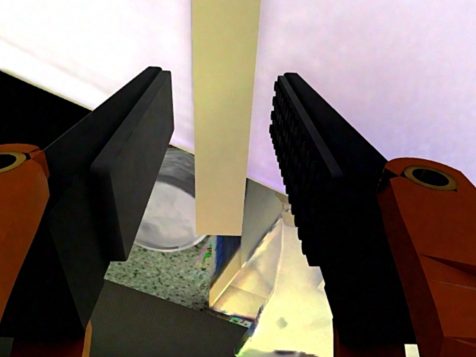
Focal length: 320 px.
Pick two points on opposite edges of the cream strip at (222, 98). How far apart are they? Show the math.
Real size ≈ 2.4 cm
Edge pixels: (193, 98), (252, 98)
Apparent size = 252 - 193 = 59 px
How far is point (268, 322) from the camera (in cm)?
71.4
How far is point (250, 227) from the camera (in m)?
0.684
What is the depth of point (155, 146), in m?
0.081
